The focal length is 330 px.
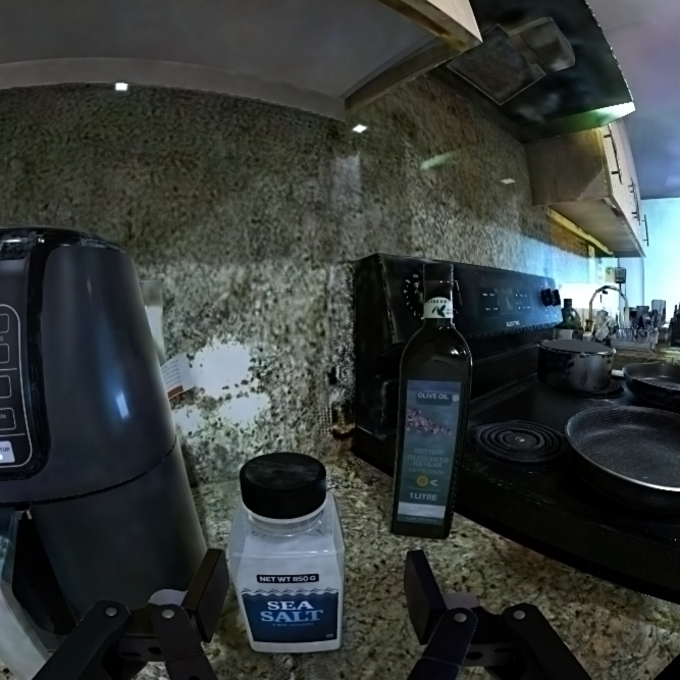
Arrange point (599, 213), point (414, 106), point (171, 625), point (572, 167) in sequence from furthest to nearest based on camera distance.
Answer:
point (599, 213) → point (572, 167) → point (414, 106) → point (171, 625)

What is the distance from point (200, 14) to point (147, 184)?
0.781 feet

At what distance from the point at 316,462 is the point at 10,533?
191 millimetres

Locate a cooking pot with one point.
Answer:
(564, 369)

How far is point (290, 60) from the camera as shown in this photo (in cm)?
37.1

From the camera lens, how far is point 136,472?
0.162 metres

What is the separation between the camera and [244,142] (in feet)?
1.359

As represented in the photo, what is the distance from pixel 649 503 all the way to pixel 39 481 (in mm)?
480

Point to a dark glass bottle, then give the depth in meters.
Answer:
[431, 378], 0.312 meters

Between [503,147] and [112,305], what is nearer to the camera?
[112,305]

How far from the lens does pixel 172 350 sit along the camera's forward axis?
15.68 inches

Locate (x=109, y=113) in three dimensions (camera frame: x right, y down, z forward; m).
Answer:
(-0.305, -0.301, 0.297)

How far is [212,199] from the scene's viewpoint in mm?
403

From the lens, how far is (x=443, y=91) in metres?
0.653

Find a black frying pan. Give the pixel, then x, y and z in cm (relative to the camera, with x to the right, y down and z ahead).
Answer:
(602, 437), at (40.9, 15.6, 39.6)

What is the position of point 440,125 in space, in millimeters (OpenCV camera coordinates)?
(244, -496, 649)

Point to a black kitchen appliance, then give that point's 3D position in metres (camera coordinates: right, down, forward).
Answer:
[70, 404], at (-0.138, 0.035, 0.131)

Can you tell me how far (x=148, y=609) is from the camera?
7.2cm

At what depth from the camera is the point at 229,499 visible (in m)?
0.412

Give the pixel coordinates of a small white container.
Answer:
[284,608]

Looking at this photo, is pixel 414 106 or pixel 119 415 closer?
pixel 119 415

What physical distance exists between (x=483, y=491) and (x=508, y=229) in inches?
29.71
